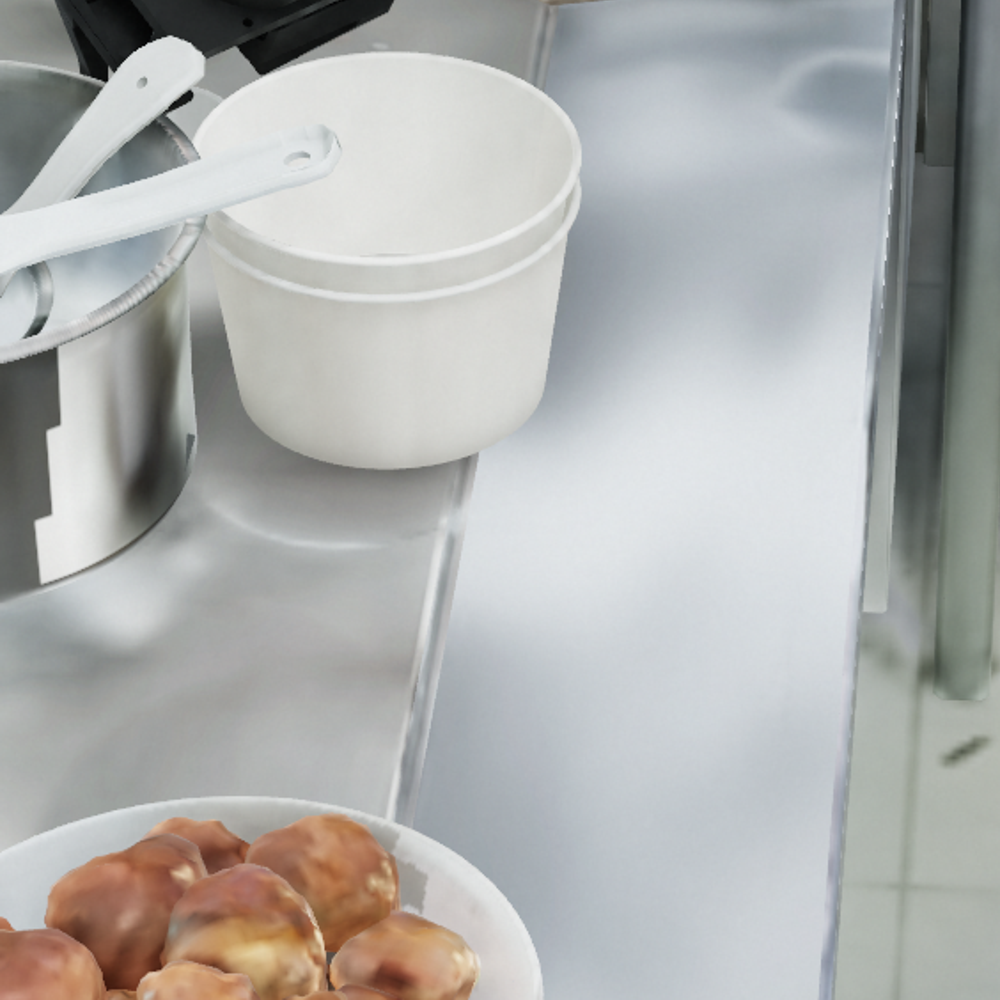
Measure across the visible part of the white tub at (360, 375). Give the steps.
Actual size: about 11.7 cm
Edges: (230, 350), (554, 316)
Apparent size = sqrt((554 - 230)^2 + (350 - 316)^2) = 326 px
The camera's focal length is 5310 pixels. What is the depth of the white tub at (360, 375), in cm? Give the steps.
Depth = focal length * actual size / apparent size = 5310 * 11.7 / 326 = 190.6 cm
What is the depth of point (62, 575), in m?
1.840
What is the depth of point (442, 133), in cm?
197.1
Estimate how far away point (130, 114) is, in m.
1.877
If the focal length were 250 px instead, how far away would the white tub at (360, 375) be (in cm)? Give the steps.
Depth = focal length * actual size / apparent size = 250 * 11.7 / 326 = 9.0 cm
